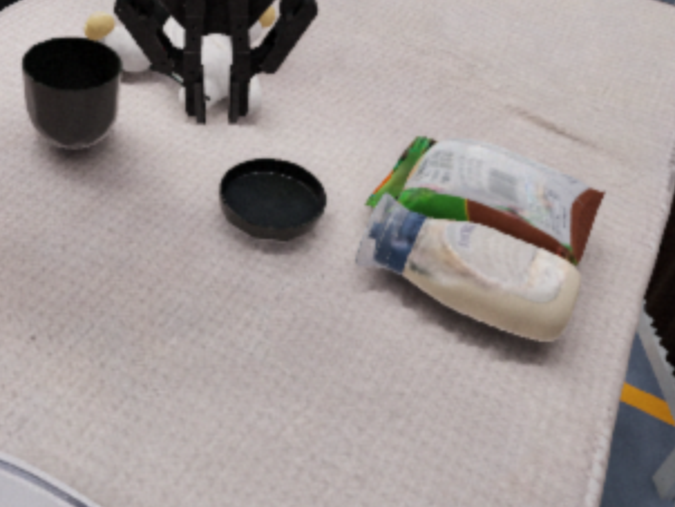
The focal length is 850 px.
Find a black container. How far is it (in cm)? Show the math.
Location: (273, 186)
Opposite edges: (219, 201), (326, 201)
Size in the image = 326 − 219 = 107 px
Physical size ≈ 8.2 cm
Distance from the camera = focal length × physical size / size in the image = 850 × 8.2 / 107 = 65.1 cm
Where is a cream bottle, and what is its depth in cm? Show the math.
Location: (521, 275)
Opposite edges: (413, 245), (573, 310)
Size in the image = √((573 − 413)² + (310 − 245)²) = 173 px
Physical size ≈ 11.1 cm
Distance from the camera = focal length × physical size / size in the image = 850 × 11.1 / 173 = 54.5 cm
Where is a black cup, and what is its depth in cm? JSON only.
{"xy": [59, 108], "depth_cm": 64.1}
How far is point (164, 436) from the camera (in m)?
0.496
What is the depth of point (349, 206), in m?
0.673
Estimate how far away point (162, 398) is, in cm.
51.5
